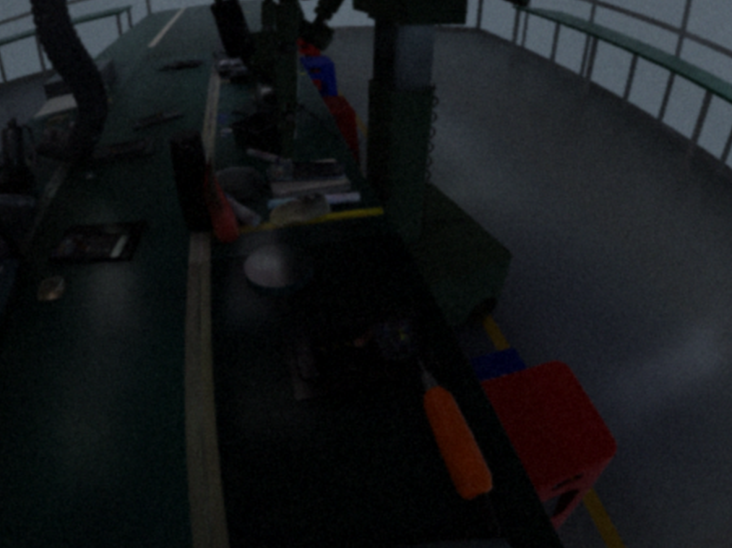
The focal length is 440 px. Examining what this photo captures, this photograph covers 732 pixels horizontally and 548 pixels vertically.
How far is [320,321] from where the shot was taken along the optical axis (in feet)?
2.140

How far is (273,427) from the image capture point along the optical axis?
51.8 cm

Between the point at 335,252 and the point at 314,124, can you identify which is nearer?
the point at 335,252

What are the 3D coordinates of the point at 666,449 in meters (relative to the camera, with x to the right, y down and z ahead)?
(1.027, 0.625, 1.203)

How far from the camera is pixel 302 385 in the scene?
55.9cm

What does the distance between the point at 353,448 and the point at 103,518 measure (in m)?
0.315

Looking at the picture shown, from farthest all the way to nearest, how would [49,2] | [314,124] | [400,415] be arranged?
[314,124], [49,2], [400,415]

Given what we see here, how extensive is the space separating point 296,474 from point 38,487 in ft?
1.114

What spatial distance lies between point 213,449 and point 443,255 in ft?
3.604

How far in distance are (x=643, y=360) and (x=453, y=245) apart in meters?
0.916

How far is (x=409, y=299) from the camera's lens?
2.273ft

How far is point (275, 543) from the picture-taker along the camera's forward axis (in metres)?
0.408

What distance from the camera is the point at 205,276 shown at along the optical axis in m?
0.712

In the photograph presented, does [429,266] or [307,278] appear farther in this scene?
[429,266]

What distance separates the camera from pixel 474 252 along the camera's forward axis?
1470 mm

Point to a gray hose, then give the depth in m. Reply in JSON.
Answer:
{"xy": [88, 122], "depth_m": 0.891}

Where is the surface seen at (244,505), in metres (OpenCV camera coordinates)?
(-0.134, 0.261, 0.439)

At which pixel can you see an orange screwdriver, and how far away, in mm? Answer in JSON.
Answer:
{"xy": [455, 451], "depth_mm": 460}

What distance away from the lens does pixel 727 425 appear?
1233 millimetres
